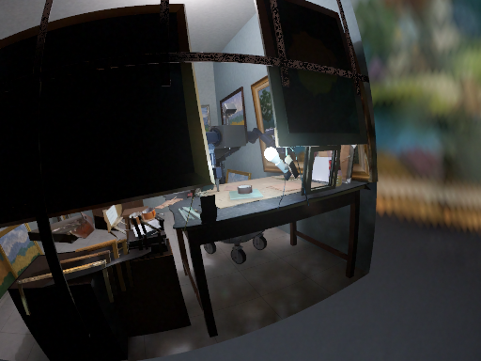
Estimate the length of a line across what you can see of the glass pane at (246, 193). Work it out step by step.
Real size ≈ 19.9 cm
Edge pixels: (229, 195), (260, 192)
Apparent size = √((260 - 229)² + (195 - 192)²) = 31 px
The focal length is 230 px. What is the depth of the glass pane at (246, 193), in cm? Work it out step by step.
Distance = focal length × real size / apparent size = 230 × 19.9 / 31 = 147.6 cm
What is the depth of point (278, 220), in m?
1.230
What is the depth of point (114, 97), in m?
0.807
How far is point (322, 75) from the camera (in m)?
1.210
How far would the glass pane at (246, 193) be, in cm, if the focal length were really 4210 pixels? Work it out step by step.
Distance = focal length × real size / apparent size = 4210 × 19.9 / 31 = 2702.5 cm
